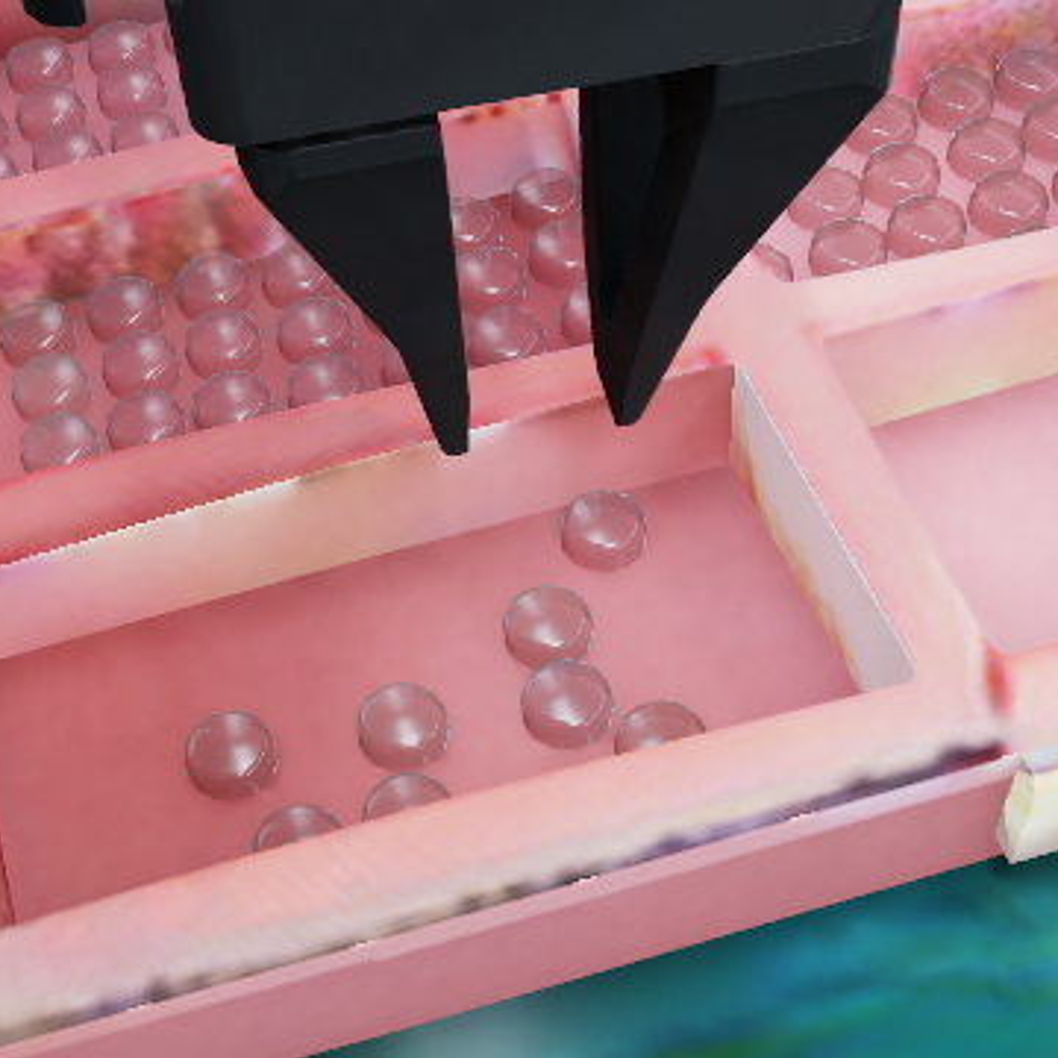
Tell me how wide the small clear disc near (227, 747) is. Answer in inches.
0.6 in
